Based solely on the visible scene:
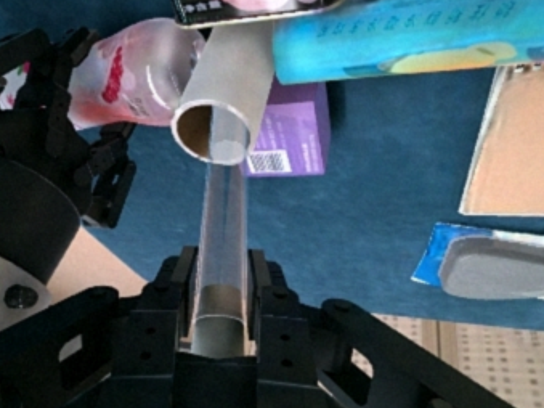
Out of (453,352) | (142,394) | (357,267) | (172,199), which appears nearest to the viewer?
(142,394)

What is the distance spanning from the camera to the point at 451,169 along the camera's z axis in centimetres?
32.0

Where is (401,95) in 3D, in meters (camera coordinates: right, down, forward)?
(0.088, -0.075, 0.273)

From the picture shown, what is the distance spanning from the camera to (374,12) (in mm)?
197

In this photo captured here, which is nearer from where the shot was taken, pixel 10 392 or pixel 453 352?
pixel 10 392

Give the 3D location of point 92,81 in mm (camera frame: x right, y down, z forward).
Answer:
(-123, -82, 234)

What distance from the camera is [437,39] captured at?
7.62 inches

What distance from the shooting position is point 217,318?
12.4cm

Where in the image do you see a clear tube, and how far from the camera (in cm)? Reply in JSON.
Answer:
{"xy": [225, 203], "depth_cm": 15.3}

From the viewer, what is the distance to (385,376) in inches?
3.58

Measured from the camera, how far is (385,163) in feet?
1.071

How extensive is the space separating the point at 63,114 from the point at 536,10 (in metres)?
0.247

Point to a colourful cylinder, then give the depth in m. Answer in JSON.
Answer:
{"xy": [461, 15], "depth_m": 0.188}

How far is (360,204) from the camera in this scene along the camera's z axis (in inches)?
14.85

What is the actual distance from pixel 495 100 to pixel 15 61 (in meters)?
0.288

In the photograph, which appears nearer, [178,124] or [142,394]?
[142,394]

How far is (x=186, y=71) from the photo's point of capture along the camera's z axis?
0.223 m

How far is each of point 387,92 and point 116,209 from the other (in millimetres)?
216

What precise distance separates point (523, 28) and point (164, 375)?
212 millimetres
